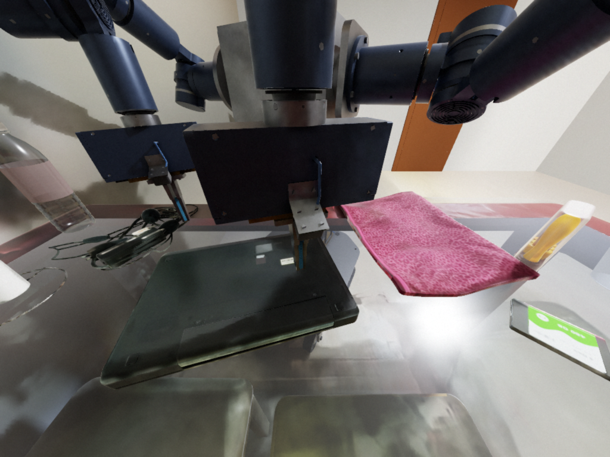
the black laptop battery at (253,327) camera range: 25.7 centimeters
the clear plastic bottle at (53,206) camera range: 43.6 centimeters
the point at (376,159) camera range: 17.0 centimeters
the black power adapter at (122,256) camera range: 38.8 centimeters
